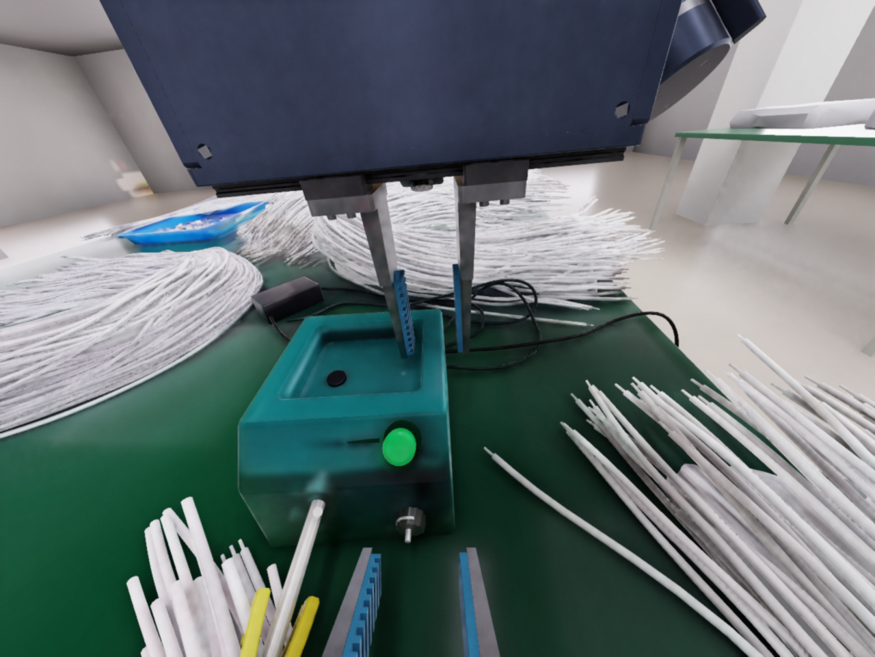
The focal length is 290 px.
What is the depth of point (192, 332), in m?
0.313
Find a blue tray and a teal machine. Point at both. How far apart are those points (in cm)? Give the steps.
Blue tray: at (150, 236), depth ≈ 69.0 cm
Teal machine: at (342, 480), depth ≈ 13.3 cm
Difference in the image plane ≈ 70.8 cm
Depth difference = 69.0 − 13.3 = 55.7 cm
Straight-line distance = √(difference in the image plane² + depth difference²) = √(70.8² + 55.7²) = 90.1 cm
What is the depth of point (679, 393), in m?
0.212
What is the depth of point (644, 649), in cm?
11.3
